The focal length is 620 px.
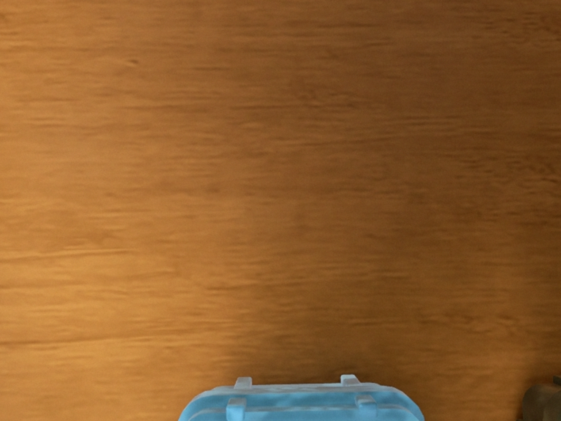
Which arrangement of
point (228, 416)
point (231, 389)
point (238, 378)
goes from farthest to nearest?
point (238, 378) → point (231, 389) → point (228, 416)

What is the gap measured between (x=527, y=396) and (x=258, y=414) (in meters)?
0.106

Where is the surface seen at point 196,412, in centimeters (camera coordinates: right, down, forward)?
(-2.3, 5.5, 16.7)

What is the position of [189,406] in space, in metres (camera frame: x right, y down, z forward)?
(-0.025, 0.054, 0.171)

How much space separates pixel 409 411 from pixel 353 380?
34mm

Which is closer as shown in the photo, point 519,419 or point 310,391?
point 310,391

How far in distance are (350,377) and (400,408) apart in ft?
0.126

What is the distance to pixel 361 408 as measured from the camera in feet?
0.525

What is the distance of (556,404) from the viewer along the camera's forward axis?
0.188m

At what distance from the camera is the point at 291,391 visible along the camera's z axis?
6.91 inches

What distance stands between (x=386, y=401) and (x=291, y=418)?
1.10 inches

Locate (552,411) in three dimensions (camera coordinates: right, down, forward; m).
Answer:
(0.082, 0.061, 0.188)

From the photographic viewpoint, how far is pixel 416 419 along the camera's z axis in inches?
6.34

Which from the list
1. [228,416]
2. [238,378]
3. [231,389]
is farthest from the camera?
[238,378]

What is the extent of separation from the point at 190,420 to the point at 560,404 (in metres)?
0.110

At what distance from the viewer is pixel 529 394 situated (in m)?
0.214

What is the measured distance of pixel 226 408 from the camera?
6.30 inches

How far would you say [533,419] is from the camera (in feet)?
0.681

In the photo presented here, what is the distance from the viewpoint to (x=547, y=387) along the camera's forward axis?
211 millimetres

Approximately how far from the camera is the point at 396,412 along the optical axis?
16.1 cm

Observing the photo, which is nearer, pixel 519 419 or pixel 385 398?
pixel 385 398
